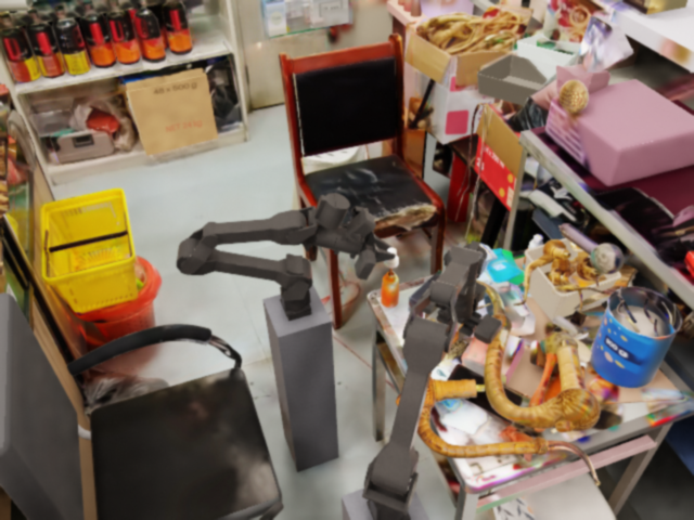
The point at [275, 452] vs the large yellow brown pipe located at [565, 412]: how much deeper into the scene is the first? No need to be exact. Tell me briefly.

The point at [275, 452] is 77 cm farther back.

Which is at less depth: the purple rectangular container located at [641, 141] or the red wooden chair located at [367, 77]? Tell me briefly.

That would be the purple rectangular container.

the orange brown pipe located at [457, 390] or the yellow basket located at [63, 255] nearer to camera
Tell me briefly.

The orange brown pipe, it seems.

